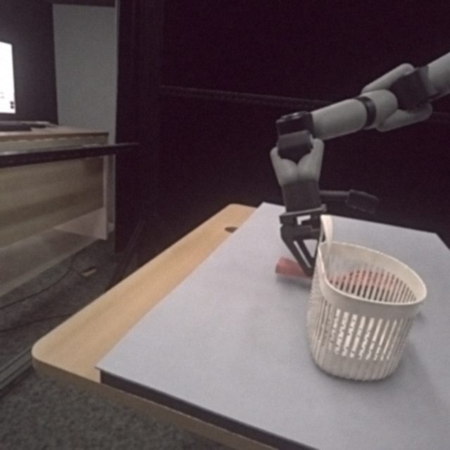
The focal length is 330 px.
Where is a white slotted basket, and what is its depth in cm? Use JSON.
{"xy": [390, 318], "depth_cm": 32.2}
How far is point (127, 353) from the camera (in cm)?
35.9
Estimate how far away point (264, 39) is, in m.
1.66
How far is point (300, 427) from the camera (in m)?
0.30
